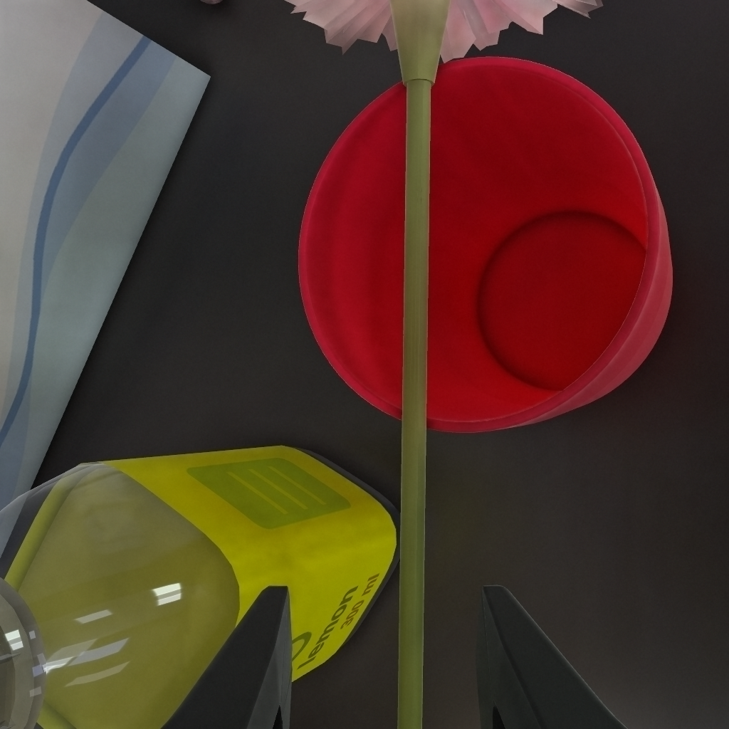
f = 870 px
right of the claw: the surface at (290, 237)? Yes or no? No.
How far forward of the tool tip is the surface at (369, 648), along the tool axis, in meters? 0.105 meters or so.
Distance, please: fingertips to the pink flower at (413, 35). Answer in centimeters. I estimate 10.6 centimeters.
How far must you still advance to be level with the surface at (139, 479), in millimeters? 67 millimeters forward.
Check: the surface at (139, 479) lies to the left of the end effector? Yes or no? Yes.
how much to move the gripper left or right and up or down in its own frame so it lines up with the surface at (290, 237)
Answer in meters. You'd move 0.027 meters left and 0.016 meters down.
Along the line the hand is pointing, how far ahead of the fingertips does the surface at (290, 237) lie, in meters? 0.186 meters or so.
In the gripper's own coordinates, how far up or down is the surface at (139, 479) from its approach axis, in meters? You'd move 0.027 meters down.
